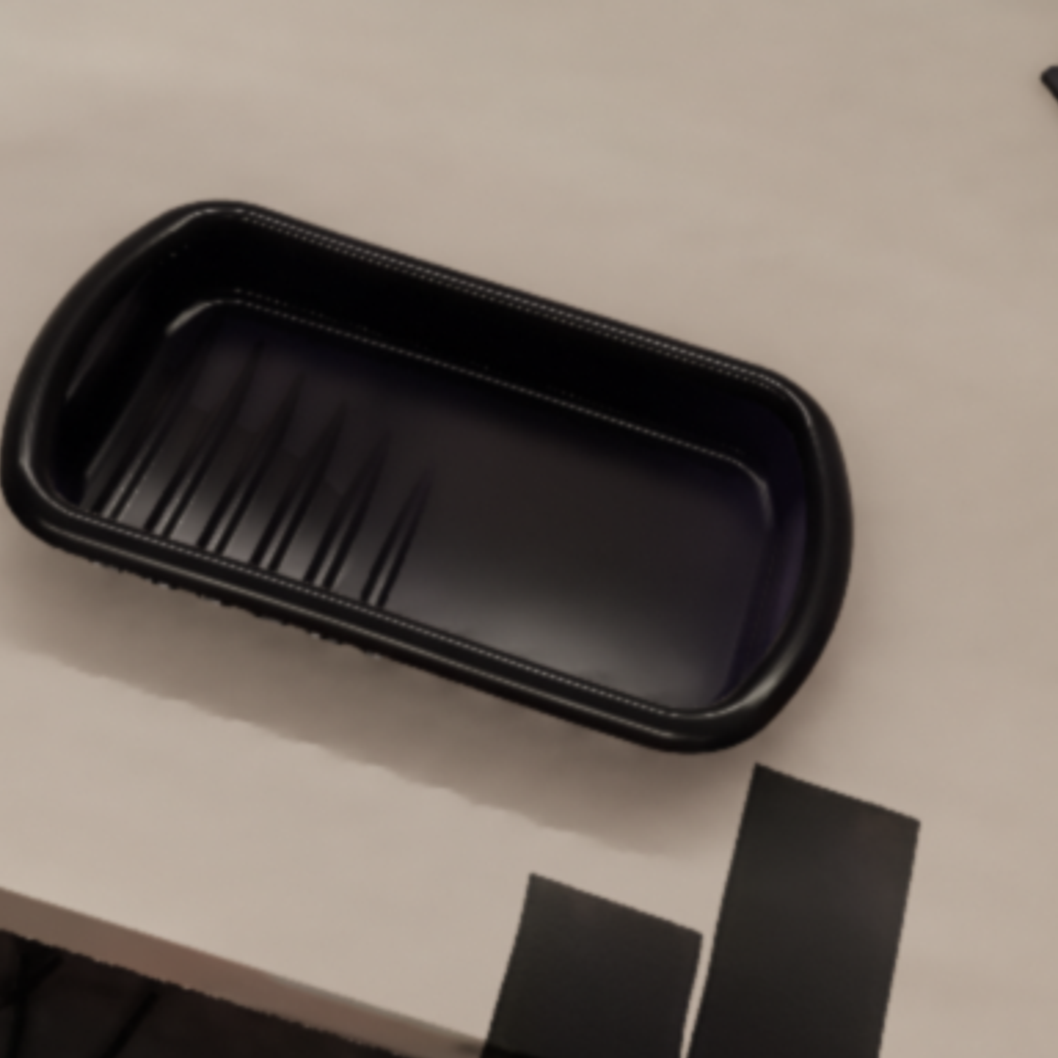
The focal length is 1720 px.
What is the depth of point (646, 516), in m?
0.539
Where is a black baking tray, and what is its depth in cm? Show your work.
Pixel: (511, 549)
Edges: (38, 334), (842, 602)
Apparent span = √((842 - 38)² + (602 - 334)²) = 847 px
Physical span ≈ 24.6 cm
Depth = focal length · physical span / apparent span = 1720 · 24.6 / 847 = 50.0 cm
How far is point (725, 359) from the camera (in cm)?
54.1
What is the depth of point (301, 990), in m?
0.445
